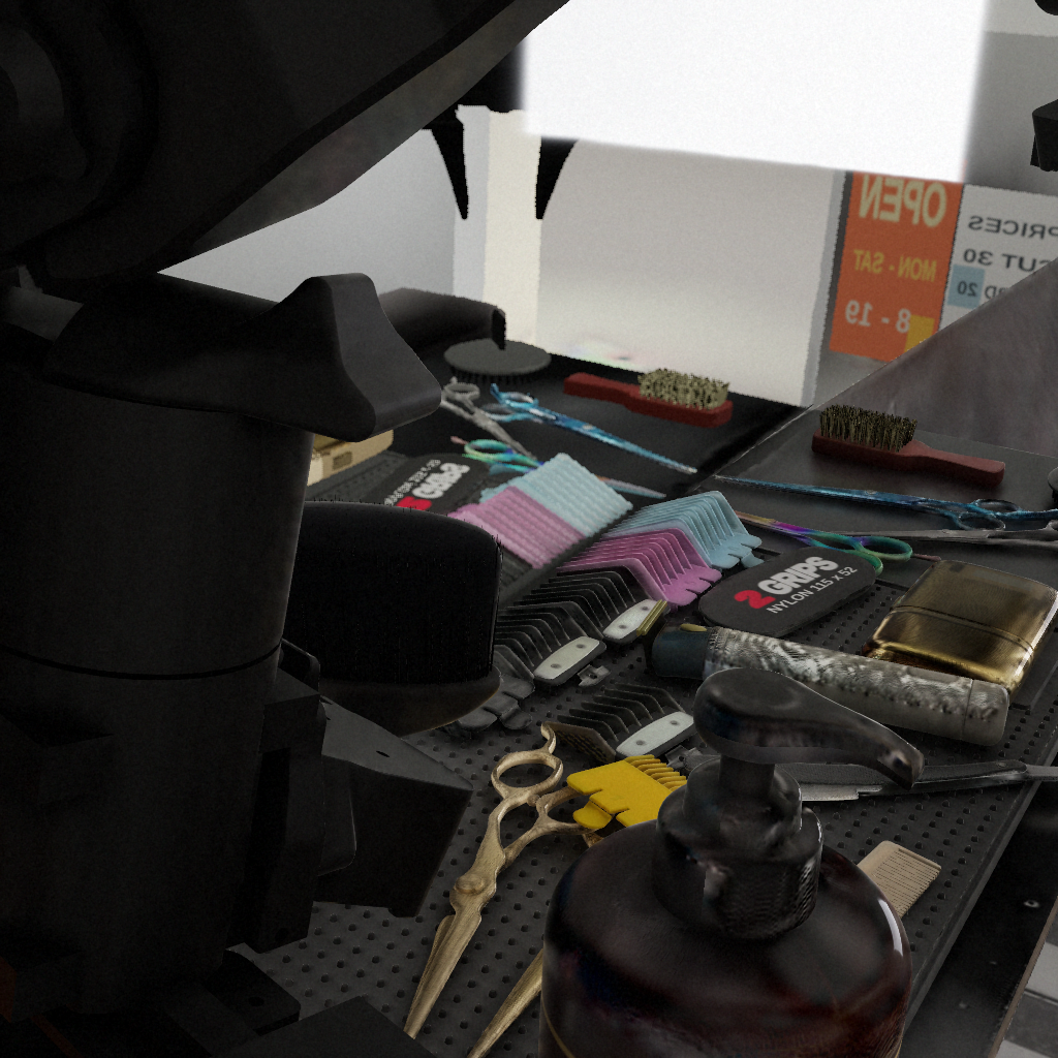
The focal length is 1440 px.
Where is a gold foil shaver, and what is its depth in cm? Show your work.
Position in the image: (953, 589)
Endpoints: (918, 578), (1052, 632)
Size in the image = √((1052 - 918)² + (632 - 578)²) = 144 px
Actual size ≈ 6.7 cm
Distance from the camera = focal length × actual size / size in the image = 1440 × 6.7 / 144 = 67.0 cm
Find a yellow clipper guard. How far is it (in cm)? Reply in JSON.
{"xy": [652, 779], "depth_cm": 54.4}
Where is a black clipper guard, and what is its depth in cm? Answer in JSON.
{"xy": [616, 733], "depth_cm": 59.0}
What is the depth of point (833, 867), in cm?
29.3
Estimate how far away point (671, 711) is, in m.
0.604
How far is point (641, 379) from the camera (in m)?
0.774
